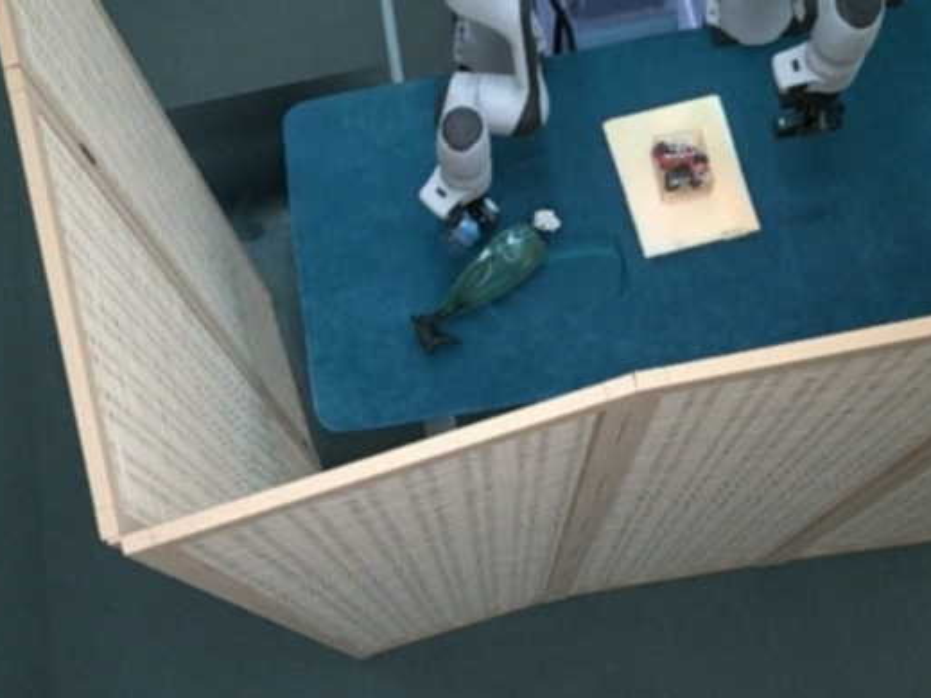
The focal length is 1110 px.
From the lens, the folding screen located at (266, 533) is about 1.2 meters away.
A gripper closing on the clear box located at (677, 160) needs an opening of about 0.1 meters.
From the clear box located at (677, 160) to the green bottle located at (519, 255) it is 0.3 meters.
